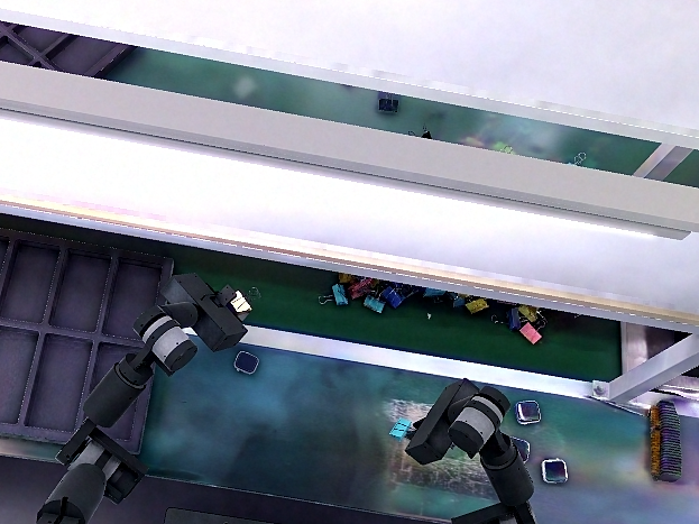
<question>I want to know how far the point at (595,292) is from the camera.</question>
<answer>about 1.54 m</answer>
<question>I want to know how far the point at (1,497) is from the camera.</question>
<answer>about 2.39 m</answer>
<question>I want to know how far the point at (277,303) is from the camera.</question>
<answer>about 1.94 m</answer>
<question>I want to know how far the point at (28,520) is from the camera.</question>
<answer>about 2.38 m</answer>
